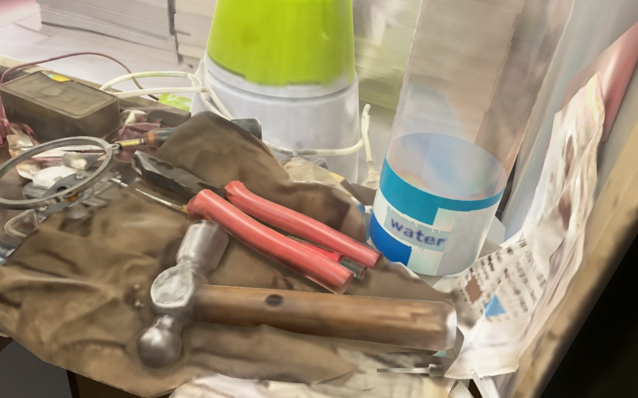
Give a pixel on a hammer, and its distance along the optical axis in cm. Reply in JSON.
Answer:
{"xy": [283, 310], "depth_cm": 33.1}

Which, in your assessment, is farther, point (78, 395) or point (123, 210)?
point (78, 395)

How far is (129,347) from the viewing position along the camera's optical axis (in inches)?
12.93

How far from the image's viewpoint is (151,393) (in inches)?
12.51

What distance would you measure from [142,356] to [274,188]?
162 mm

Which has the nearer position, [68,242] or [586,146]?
[586,146]

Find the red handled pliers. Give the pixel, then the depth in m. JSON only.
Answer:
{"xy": [301, 257], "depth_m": 0.354}

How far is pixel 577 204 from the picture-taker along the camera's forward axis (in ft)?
1.002

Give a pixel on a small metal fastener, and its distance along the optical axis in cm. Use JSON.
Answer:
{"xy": [432, 368], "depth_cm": 32.8}

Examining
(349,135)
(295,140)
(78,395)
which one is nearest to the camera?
(295,140)

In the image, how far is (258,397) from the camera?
313 mm

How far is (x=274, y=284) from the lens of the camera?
0.359 meters

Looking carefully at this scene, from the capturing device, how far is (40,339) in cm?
32.9

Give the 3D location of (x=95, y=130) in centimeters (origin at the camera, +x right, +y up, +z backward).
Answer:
(-19.2, 5.9, -48.8)

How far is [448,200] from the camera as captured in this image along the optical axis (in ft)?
1.144

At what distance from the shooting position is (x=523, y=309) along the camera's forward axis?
0.350 metres

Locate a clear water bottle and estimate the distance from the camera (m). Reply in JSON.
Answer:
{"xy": [468, 121], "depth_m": 0.317}

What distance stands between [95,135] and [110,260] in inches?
6.64

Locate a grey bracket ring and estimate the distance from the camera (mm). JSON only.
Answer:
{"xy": [44, 202], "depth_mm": 371}

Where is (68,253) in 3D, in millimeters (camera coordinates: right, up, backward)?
(-161, -35, -366)

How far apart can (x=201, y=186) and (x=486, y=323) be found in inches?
8.72

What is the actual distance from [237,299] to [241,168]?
0.132 m
